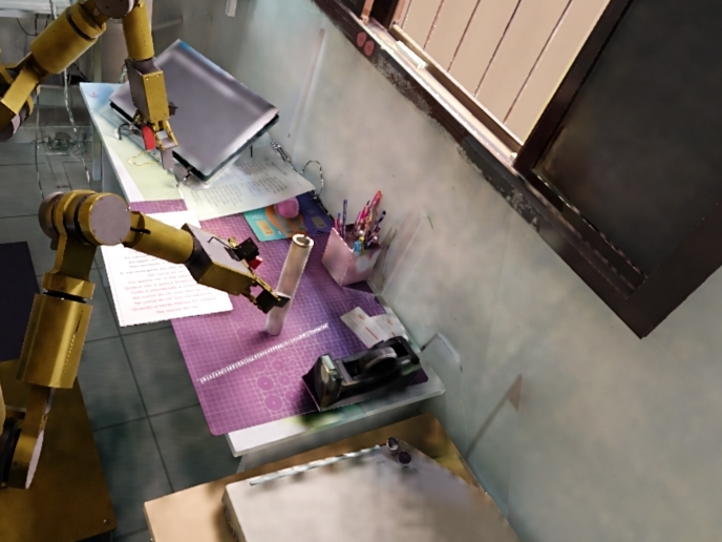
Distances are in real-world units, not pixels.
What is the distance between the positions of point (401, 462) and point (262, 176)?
776 mm

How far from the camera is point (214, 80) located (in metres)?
1.420

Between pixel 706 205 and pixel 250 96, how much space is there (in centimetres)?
100.0

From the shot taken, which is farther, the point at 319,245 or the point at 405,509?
the point at 319,245

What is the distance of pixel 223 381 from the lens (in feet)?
3.163

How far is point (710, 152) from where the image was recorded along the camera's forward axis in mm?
751

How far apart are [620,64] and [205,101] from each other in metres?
0.925

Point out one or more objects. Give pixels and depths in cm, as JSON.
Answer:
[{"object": "black tape dispenser", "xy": [373, 381], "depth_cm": 101.3}, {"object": "pink pen holder", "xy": [341, 262], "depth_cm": 121.5}]

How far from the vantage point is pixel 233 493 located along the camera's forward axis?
855mm

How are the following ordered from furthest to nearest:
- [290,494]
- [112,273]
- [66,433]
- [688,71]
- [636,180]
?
[66,433] → [112,273] → [290,494] → [636,180] → [688,71]

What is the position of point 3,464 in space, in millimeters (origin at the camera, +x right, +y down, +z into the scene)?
(-416, 225, 610)

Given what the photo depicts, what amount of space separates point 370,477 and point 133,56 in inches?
34.43

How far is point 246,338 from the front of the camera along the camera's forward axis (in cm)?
105.1

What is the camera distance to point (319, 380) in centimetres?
97.5

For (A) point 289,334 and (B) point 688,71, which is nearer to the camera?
(B) point 688,71

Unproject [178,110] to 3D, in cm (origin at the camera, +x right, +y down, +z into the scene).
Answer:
(-44.4, -38.4, 137.9)

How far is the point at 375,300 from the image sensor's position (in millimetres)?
1243

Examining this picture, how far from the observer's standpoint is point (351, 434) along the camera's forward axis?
3.664 feet
